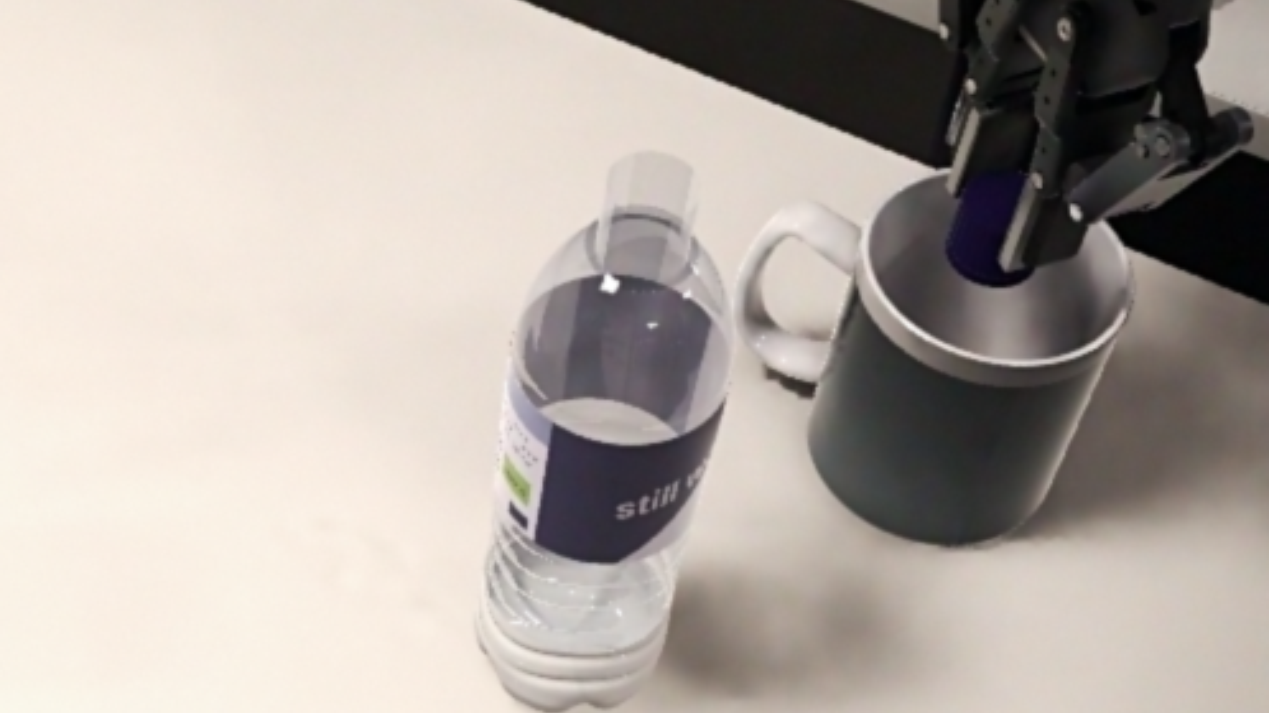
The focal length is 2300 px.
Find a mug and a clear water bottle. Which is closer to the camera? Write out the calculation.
Mug: at (984, 395), depth ≈ 73.6 cm
Clear water bottle: at (612, 406), depth ≈ 62.4 cm
Comparison: 62.4 < 73.6
Answer: clear water bottle
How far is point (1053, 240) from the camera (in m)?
0.705
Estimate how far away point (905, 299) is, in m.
0.823
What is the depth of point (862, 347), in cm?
76.0
